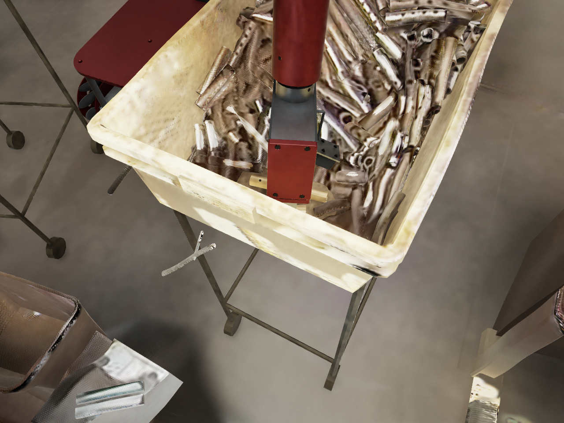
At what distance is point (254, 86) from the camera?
1.909 ft

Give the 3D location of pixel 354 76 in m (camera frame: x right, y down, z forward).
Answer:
(0.093, -0.176, 0.555)

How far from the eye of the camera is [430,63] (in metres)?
0.488

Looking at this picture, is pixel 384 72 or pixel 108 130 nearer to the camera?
pixel 108 130

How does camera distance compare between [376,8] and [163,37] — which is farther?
[163,37]

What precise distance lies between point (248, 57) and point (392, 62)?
188 millimetres

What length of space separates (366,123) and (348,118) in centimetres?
3.2

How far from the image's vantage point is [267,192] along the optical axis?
411mm

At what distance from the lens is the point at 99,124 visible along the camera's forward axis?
1.442 ft

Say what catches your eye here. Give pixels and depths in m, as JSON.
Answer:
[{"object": "metal stand", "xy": [356, 301], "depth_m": 0.546}]

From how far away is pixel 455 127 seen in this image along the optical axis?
41.4 centimetres

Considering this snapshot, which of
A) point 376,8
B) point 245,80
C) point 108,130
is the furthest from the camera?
point 245,80

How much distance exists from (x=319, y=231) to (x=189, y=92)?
0.304 meters

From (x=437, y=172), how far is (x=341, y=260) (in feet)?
0.387

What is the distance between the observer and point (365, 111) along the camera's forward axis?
1.843ft

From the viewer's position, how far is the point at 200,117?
1.969ft

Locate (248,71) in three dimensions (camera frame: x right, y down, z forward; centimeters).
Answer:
(-4.5, -18.7, 57.2)

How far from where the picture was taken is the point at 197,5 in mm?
1297
